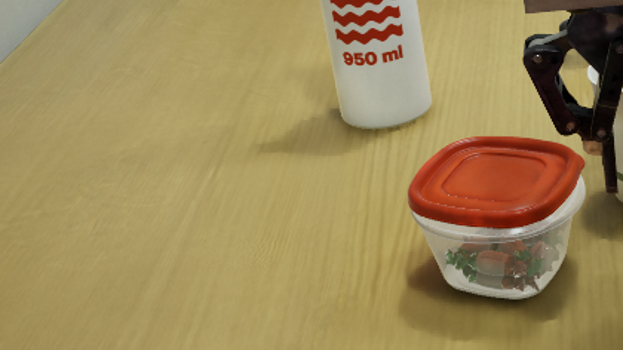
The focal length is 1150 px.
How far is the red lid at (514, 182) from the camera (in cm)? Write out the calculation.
True size ≈ 11.8 cm
Endpoints: (411, 182), (577, 182)
Size in the image = 577 - 411 = 166 px
Distance from the camera = focal length × true size / size in the image = 1150 × 11.8 / 166 = 81.7 cm
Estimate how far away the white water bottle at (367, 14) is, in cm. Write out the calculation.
True size ≈ 9.0 cm
Endpoints: (323, 23), (418, 6)
Size in the image = √((418 - 323)² + (23 - 6)²) = 97 px
Distance from the camera = focal length × true size / size in the image = 1150 × 9.0 / 97 = 106.7 cm
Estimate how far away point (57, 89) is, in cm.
133.4
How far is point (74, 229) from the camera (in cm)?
101.6
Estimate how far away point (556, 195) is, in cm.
78.0
